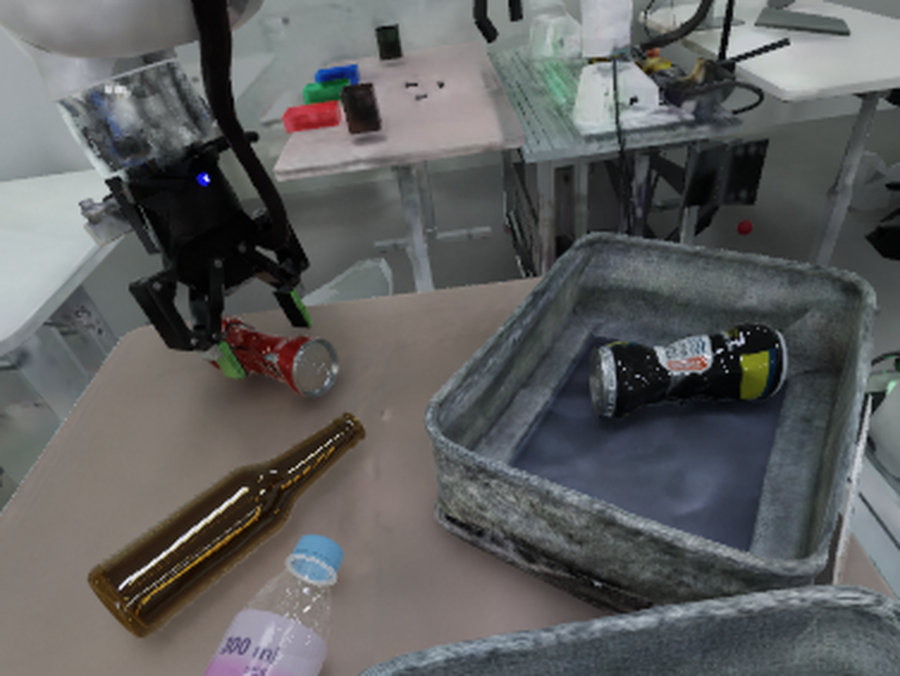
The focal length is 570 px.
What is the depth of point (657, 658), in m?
0.23
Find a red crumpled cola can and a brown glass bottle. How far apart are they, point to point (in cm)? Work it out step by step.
Red crumpled cola can: at (299, 357), depth ~ 47.9 cm
Brown glass bottle: at (161, 593), depth ~ 33.2 cm
Offset across the image ~ 15.6 cm
Depth offset = 47.9 - 33.2 = 14.7 cm
Distance = sqrt(offset across the image**2 + depth offset**2) = sqrt(15.6**2 + 14.7**2) = 21.4 cm
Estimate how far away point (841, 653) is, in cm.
22.7
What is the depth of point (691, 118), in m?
1.32
